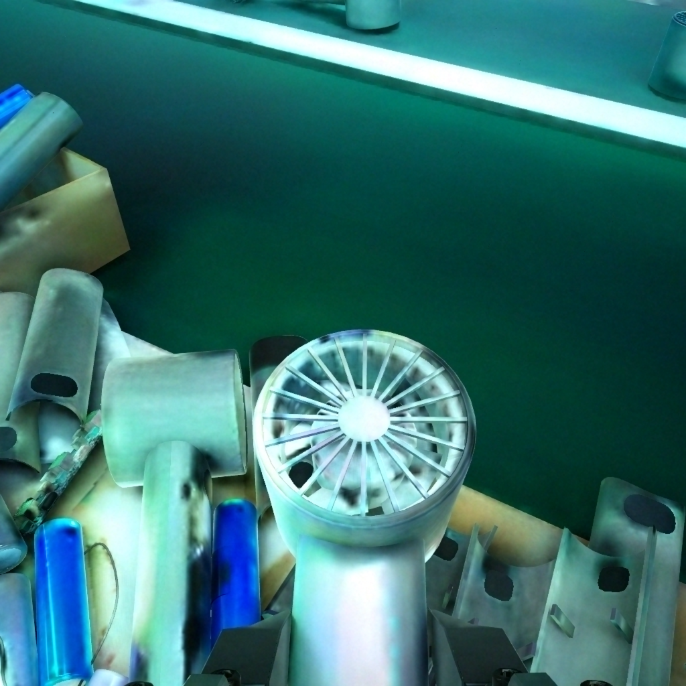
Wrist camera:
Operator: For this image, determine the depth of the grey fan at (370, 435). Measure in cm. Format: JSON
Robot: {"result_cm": 16}
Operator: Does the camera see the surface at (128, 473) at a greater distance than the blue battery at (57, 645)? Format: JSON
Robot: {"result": true}
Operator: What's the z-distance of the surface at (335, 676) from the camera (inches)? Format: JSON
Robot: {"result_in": 6}
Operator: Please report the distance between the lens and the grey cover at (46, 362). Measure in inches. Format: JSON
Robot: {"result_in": 12}
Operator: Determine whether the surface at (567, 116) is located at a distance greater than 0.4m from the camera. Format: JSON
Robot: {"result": true}
